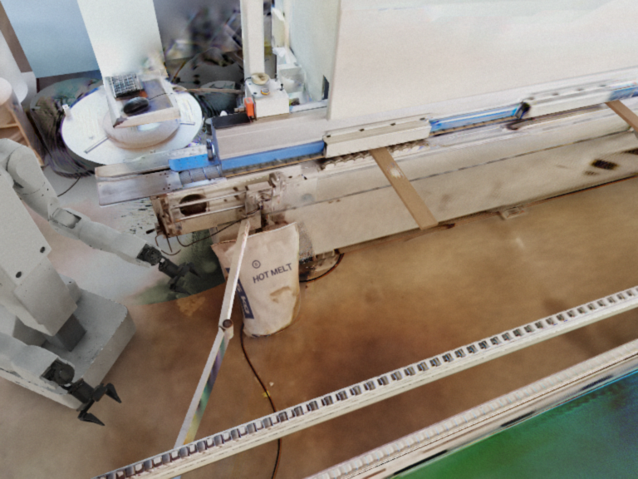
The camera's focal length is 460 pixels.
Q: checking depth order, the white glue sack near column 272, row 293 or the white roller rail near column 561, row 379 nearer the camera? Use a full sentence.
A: The nearer to the camera, of the white glue sack near column 272, row 293 and the white roller rail near column 561, row 379, is the white roller rail.
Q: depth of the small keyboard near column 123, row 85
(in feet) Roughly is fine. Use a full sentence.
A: The small keyboard near column 123, row 85 has a depth from the camera of 6 feet.
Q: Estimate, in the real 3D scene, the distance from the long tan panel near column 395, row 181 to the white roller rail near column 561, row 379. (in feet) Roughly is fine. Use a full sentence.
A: Measured point to point, the long tan panel near column 395, row 181 and the white roller rail near column 561, row 379 are 3 feet apart.
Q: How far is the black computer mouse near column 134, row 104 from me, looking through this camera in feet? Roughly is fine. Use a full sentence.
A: From the viewpoint of this photo, the black computer mouse near column 134, row 104 is 6 feet away.
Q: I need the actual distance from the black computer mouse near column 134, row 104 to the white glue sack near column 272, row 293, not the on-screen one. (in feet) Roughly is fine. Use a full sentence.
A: A straight line from the black computer mouse near column 134, row 104 to the white glue sack near column 272, row 293 would be 4 feet long.
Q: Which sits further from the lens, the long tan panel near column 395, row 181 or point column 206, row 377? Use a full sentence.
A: Out of point column 206, row 377 and the long tan panel near column 395, row 181, the one further from the camera is the long tan panel near column 395, row 181.
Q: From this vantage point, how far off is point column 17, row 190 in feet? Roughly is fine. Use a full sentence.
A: The estimated depth of point column 17, row 190 from the camera is 6 feet.
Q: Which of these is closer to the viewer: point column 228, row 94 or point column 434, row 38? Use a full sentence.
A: Comparing point column 228, row 94 and point column 434, row 38, the smaller distance from the camera belongs to point column 434, row 38.
